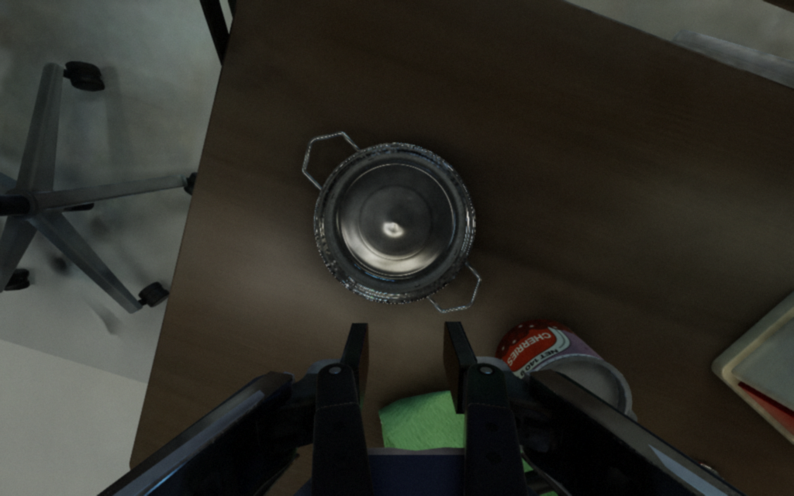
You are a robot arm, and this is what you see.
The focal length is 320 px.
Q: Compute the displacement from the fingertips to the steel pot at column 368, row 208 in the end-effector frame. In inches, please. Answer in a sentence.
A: The fingertips need to go 1.0 inches to the left, 2.1 inches up and 3.4 inches forward.
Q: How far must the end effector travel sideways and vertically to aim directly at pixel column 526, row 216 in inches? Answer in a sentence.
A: Go 3.4 inches to the right and 1.9 inches up.
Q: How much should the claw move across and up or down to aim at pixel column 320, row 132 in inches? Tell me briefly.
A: 2.2 inches to the left and 4.2 inches up.
